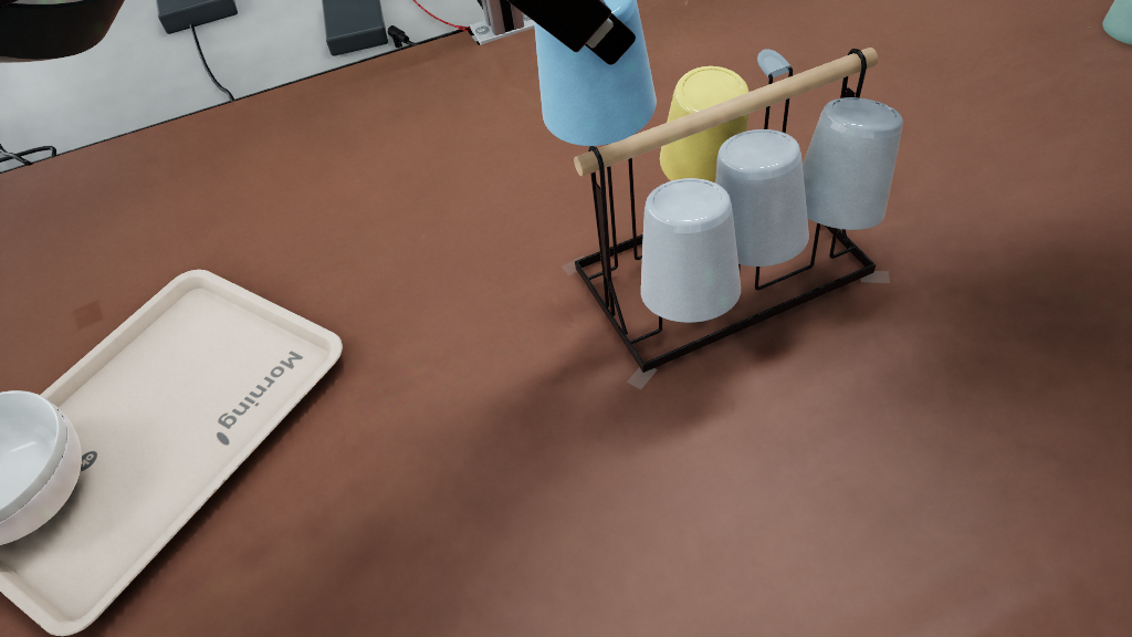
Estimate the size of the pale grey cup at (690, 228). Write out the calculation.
Real size: about 10.2 cm
Edges: (690, 178), (690, 322)
Size in the image = 322 - 178 = 144 px
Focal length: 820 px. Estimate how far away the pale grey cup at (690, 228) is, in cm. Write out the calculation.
Distance = focal length * real size / size in the image = 820 * 10.2 / 144 = 58.1 cm
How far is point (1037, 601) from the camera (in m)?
0.53
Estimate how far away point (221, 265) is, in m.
0.81
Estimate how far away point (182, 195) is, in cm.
88.5
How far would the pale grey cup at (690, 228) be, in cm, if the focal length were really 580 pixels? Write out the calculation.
Distance = focal length * real size / size in the image = 580 * 10.2 / 144 = 41.1 cm
